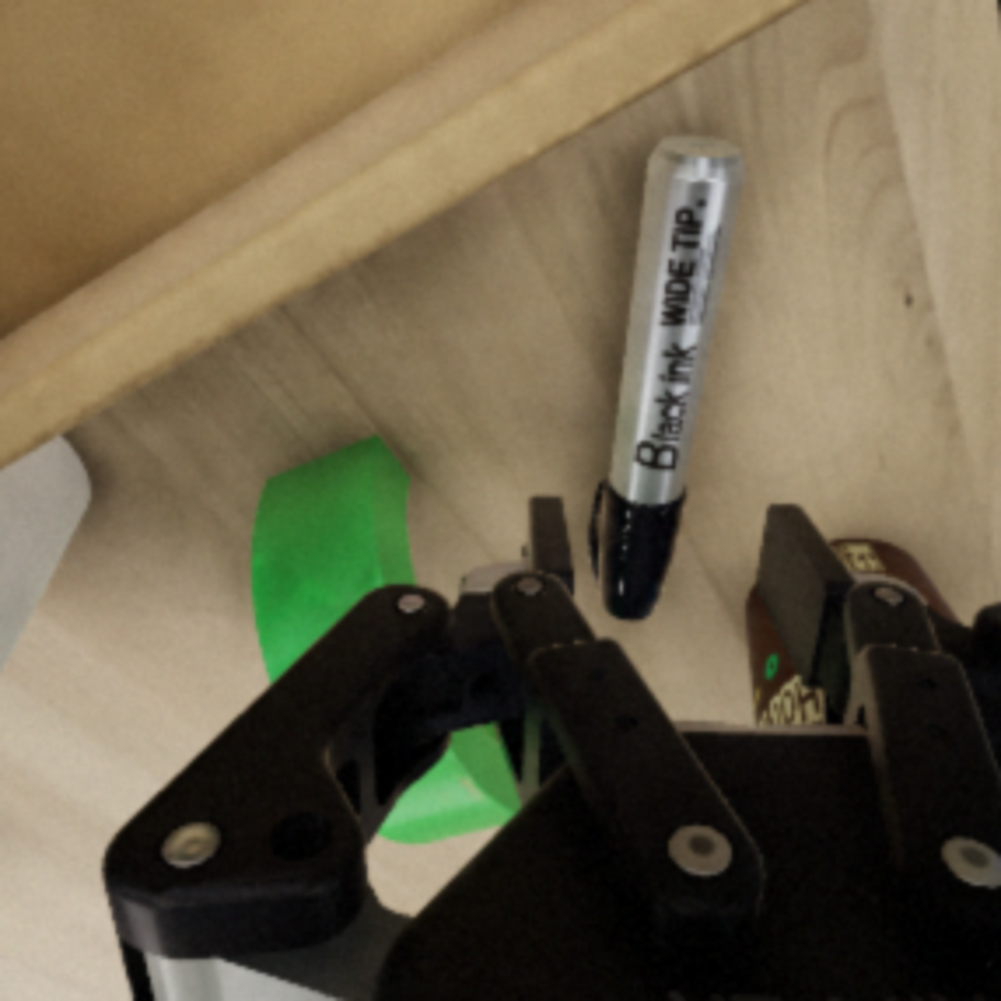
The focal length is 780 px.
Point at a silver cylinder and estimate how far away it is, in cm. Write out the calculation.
Position in the image: (684, 337)
Edges: (648, 503), (701, 137)
Size in the image = √((701 - 648)² + (503 - 137)²) = 370 px
Physical size ≈ 9.0 cm
Depth = focal length · physical size / size in the image = 780 · 9.0 / 370 = 19.0 cm
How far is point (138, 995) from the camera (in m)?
0.080
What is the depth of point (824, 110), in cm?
17.1
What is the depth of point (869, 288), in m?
0.196
